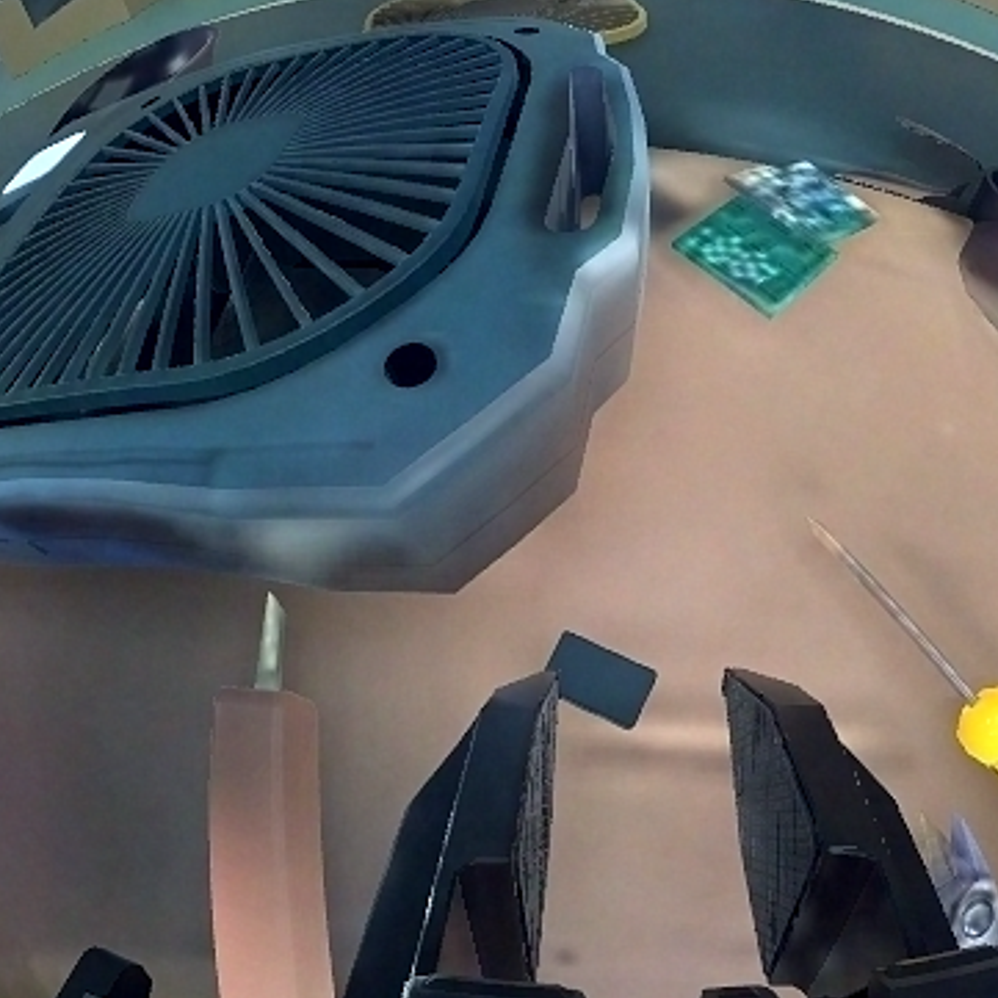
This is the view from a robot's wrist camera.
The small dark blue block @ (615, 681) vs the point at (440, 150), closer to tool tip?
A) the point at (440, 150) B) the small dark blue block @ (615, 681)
B
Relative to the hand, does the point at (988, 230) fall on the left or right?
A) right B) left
A
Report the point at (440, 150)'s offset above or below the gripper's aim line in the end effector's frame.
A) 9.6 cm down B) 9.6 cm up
B
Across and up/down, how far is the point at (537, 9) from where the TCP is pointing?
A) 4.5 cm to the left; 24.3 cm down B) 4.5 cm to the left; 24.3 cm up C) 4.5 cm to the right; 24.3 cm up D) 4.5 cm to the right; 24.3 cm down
B
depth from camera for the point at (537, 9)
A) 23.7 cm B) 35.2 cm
A
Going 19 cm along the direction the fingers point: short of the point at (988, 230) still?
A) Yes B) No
B
